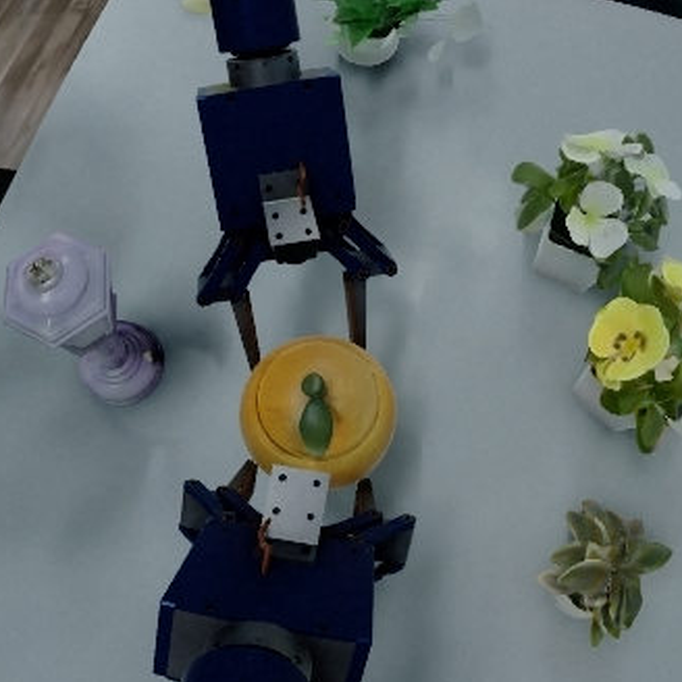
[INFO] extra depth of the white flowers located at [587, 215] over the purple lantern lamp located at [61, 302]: 10.6 centimeters
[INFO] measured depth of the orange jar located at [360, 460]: 38.9 centimeters
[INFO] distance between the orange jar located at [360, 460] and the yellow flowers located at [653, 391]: 22.2 centimeters
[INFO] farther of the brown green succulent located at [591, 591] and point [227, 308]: point [227, 308]
